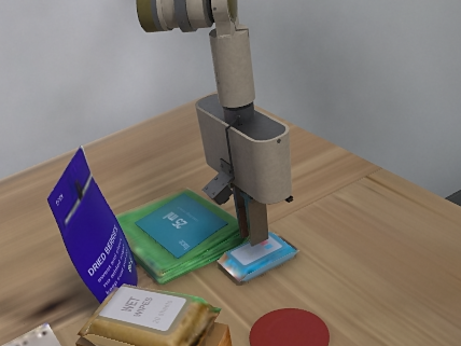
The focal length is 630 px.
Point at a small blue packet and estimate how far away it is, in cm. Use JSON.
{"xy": [253, 261], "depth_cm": 82.2}
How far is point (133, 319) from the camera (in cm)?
63.6
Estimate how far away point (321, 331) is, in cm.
72.7
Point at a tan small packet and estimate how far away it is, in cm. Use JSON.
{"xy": [127, 319], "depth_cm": 63.7}
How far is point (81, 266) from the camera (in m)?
0.76
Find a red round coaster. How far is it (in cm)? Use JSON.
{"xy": [299, 328], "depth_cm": 73.7}
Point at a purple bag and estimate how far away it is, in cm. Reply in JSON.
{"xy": [84, 227], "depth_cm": 77.1}
